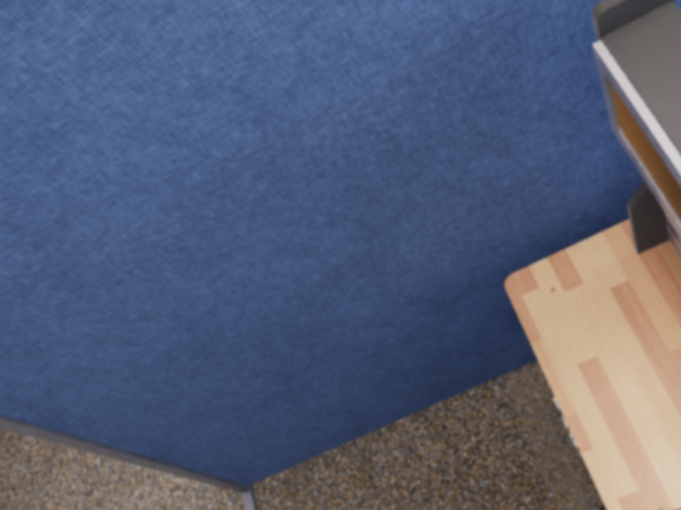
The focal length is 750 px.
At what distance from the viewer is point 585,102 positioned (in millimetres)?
916

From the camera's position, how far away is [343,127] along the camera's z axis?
838mm

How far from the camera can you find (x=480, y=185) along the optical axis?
1004mm

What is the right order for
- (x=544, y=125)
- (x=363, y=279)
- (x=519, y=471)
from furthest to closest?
(x=519, y=471)
(x=363, y=279)
(x=544, y=125)

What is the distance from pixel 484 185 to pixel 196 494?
4.030 feet

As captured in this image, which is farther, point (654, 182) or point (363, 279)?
point (363, 279)

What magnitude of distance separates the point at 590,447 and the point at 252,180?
0.581 meters

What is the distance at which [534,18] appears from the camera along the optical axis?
77.6 centimetres

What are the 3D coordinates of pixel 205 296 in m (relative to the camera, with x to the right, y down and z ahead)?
(-0.188, 0.058, 1.049)

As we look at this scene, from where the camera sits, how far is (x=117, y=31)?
657mm

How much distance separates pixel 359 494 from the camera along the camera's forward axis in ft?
5.535

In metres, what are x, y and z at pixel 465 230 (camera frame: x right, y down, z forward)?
(0.183, -0.035, 1.090)

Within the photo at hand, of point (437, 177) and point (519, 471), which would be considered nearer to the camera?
point (437, 177)

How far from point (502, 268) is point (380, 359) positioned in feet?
0.998

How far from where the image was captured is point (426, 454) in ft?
5.442

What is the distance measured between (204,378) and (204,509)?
0.724 metres

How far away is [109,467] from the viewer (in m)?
2.011

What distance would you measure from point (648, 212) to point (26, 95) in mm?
770

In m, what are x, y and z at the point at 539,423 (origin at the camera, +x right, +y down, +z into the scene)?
(0.419, 0.355, 1.582)

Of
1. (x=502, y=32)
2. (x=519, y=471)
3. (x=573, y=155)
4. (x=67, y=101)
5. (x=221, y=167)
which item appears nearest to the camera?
(x=67, y=101)

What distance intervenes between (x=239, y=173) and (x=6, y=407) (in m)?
0.596

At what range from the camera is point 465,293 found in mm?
1257

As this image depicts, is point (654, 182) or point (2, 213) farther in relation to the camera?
point (2, 213)
